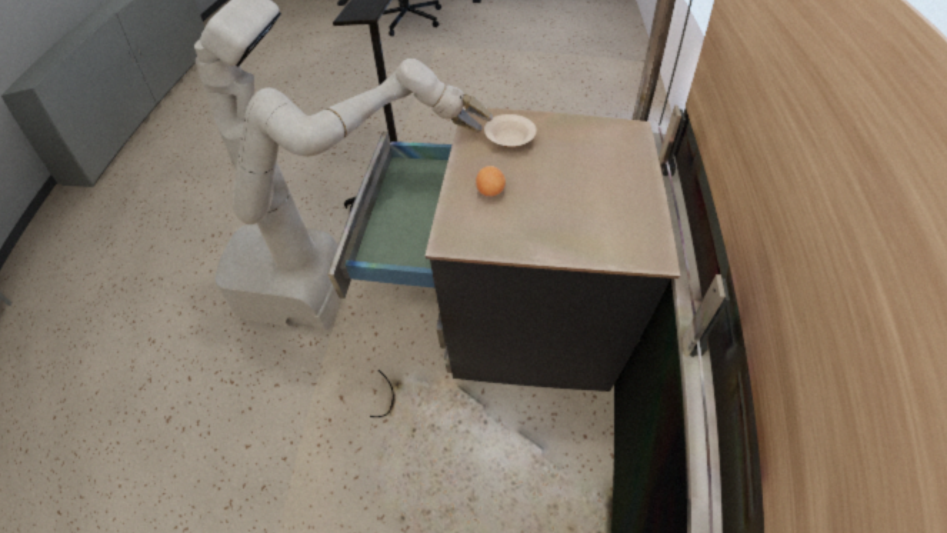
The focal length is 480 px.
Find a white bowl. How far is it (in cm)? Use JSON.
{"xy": [512, 132], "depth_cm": 145.9}
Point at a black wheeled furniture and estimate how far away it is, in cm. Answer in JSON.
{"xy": [372, 10], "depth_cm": 168.6}
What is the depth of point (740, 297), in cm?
97.9
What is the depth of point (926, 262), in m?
0.416
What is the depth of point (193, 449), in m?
1.572
